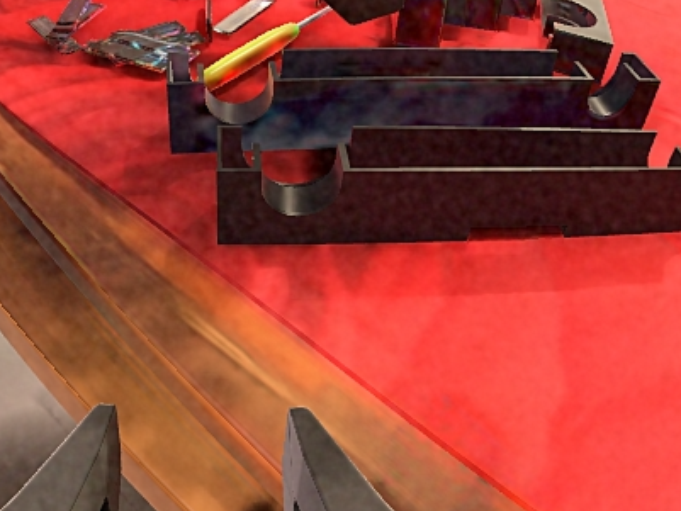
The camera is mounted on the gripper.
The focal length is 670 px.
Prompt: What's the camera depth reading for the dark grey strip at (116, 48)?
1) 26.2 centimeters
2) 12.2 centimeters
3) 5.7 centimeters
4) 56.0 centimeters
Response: 1

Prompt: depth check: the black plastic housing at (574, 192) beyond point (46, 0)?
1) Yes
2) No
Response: 2

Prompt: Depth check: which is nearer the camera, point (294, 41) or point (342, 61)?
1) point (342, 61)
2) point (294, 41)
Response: 1

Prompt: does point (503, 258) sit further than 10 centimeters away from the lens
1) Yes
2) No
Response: 1

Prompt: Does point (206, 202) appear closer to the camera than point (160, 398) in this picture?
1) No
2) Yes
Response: 1

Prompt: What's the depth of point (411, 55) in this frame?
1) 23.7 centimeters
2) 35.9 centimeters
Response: 1

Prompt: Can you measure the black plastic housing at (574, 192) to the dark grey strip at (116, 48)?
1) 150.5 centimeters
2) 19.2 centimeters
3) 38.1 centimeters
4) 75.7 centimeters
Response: 2

